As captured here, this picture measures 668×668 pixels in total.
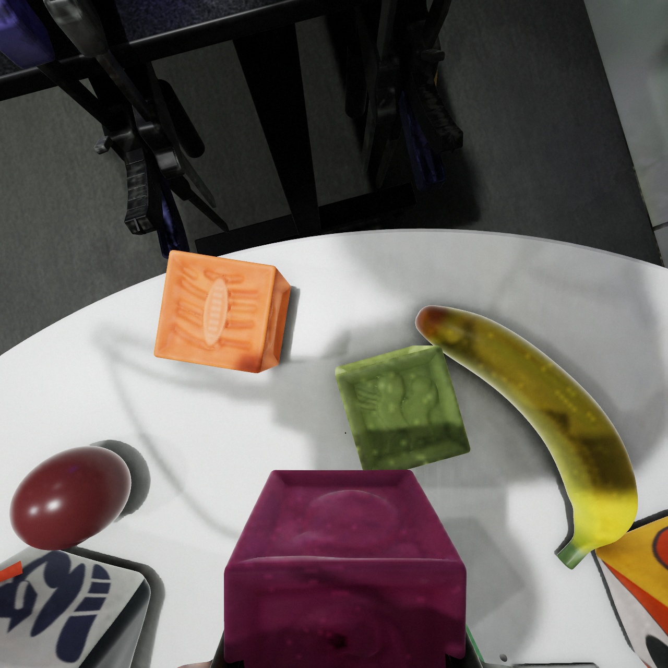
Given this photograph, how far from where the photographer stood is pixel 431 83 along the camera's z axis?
251 mm

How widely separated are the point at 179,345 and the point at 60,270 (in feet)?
3.630

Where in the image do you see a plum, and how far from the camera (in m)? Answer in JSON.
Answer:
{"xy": [53, 512], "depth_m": 0.162}

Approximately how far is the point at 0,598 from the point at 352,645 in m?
0.202

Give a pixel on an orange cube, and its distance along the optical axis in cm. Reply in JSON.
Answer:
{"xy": [232, 331], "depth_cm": 16.2}

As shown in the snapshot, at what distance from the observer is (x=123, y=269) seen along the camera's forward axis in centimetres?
96.3

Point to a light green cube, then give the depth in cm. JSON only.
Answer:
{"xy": [392, 414], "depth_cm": 15.8}

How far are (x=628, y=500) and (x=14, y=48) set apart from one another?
1.319 ft

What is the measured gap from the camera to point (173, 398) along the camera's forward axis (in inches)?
8.36

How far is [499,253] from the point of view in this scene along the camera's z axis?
0.700ft

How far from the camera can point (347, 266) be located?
0.214 m

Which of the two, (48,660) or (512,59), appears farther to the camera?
(512,59)

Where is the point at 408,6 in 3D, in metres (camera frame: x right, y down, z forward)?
(0.056, -0.248, 0.246)

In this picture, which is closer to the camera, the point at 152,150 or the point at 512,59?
the point at 152,150

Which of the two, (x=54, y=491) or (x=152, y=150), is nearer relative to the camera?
(x=54, y=491)

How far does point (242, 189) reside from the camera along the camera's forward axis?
965mm

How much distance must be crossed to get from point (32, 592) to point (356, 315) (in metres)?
0.231

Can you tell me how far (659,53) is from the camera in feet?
2.668

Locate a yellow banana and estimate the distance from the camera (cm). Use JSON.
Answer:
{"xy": [497, 347], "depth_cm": 17.8}

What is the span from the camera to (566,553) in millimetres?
201

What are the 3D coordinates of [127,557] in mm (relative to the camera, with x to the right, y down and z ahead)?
(-133, 144, 210)
